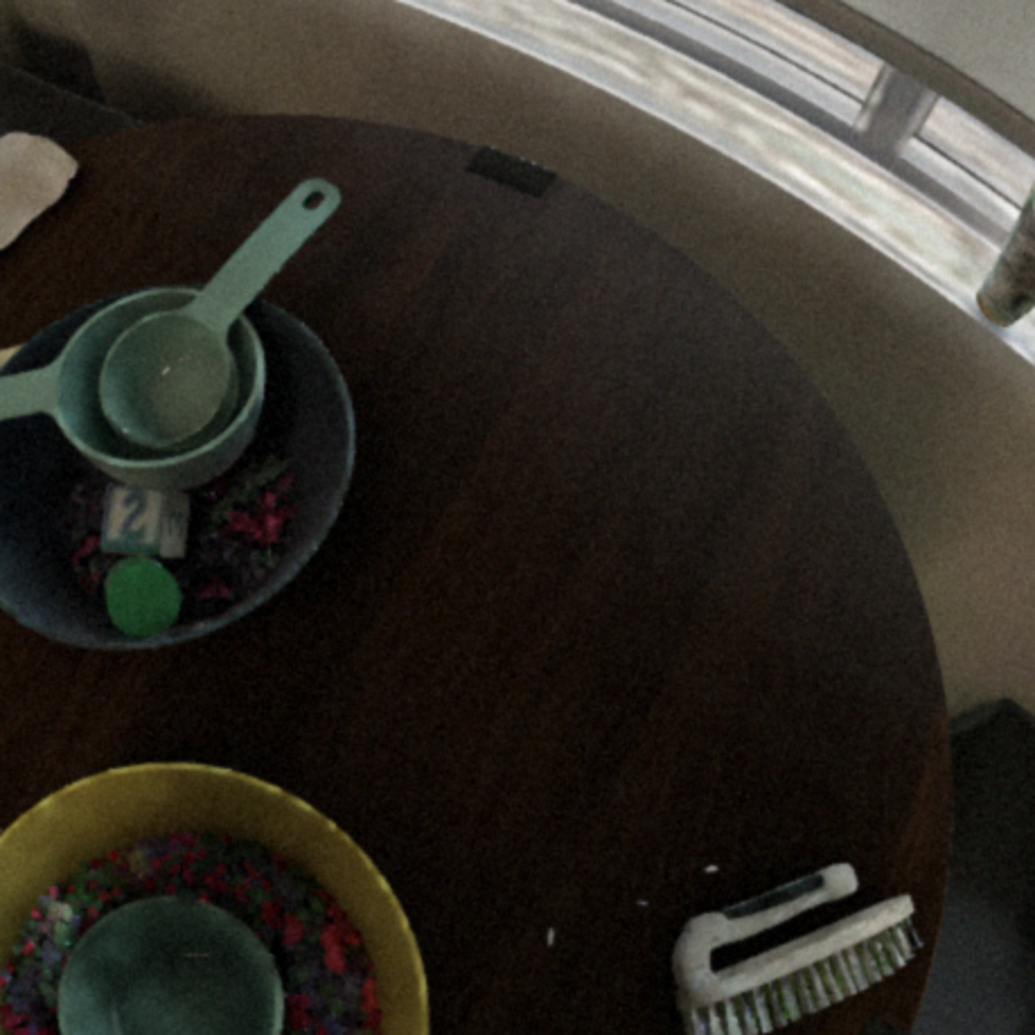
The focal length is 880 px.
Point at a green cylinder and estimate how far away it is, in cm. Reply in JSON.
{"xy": [134, 596], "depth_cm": 32.5}
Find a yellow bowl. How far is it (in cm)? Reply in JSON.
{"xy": [5, 880], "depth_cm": 29.7}
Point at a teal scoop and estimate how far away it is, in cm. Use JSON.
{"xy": [181, 975], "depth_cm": 31.9}
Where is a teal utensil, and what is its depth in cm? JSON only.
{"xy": [158, 359], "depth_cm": 39.1}
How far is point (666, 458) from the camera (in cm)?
42.3
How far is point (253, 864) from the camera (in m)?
0.323
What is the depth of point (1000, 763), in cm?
102.7
